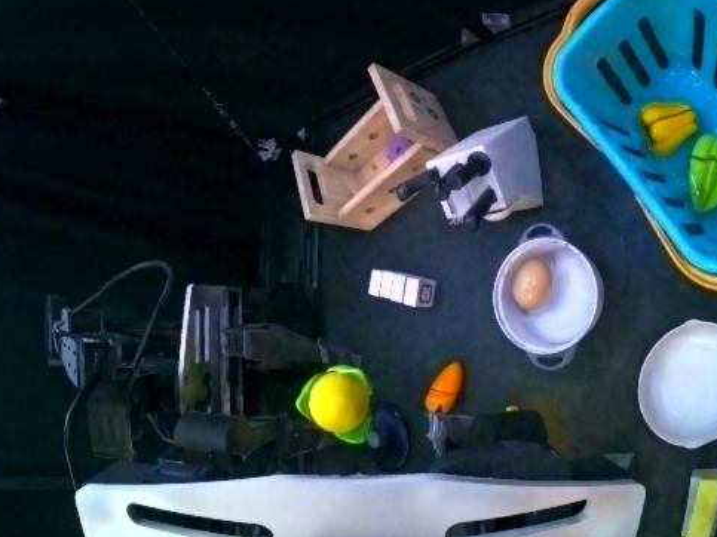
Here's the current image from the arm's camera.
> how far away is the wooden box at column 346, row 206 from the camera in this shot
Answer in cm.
About 58.0cm.
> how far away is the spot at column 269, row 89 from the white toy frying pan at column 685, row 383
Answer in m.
About 0.740m.
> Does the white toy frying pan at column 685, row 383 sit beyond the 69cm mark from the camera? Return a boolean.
False
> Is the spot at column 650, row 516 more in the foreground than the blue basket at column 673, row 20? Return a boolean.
False
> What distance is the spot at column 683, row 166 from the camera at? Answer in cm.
About 30.0cm.
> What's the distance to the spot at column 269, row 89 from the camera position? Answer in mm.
About 654mm.
